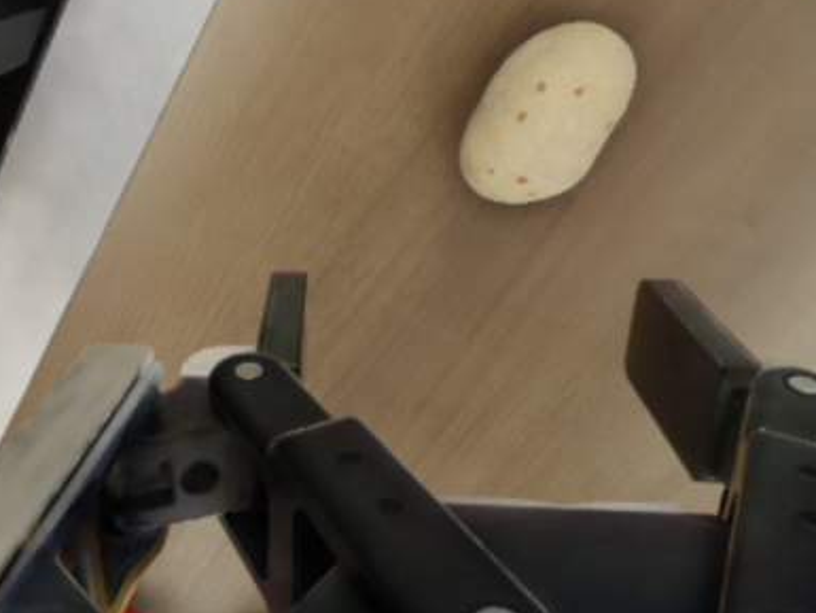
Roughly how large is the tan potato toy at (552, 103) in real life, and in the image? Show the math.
True size ≈ 6.0 cm
Opposite edges: (493, 200), (601, 25)
Size in the image = √((601 − 493)² + (200 − 25)²) = 206 px
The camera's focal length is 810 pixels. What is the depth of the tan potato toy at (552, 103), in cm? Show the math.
Distance from the camera = focal length × true size ÷ size in the image = 810 × 6.0 ÷ 206 = 23.6 cm
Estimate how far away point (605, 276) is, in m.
0.297
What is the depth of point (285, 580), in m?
0.102
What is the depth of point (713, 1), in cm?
25.6
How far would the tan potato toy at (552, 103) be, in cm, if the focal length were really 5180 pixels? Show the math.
Distance from the camera = focal length × true size ÷ size in the image = 5180 × 6.0 ÷ 206 = 150.9 cm
